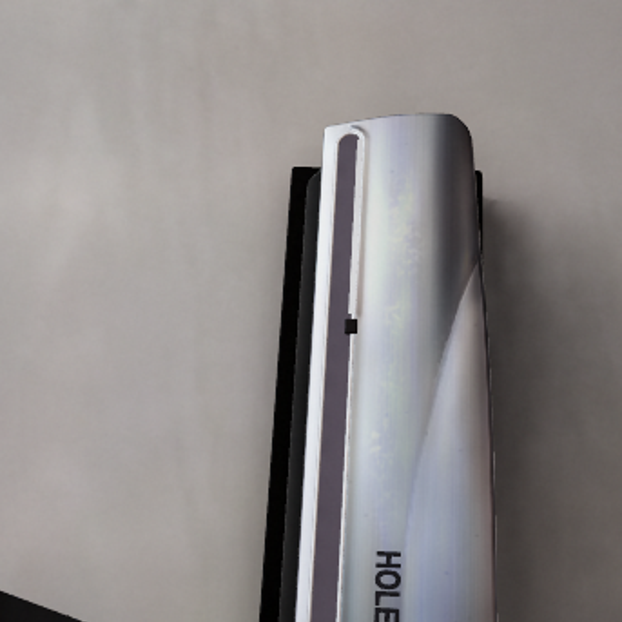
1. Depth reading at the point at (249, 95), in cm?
22.7 cm.
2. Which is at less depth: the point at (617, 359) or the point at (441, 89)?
The point at (617, 359).
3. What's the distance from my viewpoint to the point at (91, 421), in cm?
20.0 cm.
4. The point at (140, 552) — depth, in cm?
18.6 cm.
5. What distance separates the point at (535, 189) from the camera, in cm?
20.4 cm.
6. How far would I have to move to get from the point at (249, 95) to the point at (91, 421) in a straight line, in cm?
11.6 cm.
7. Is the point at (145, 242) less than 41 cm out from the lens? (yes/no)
Yes.
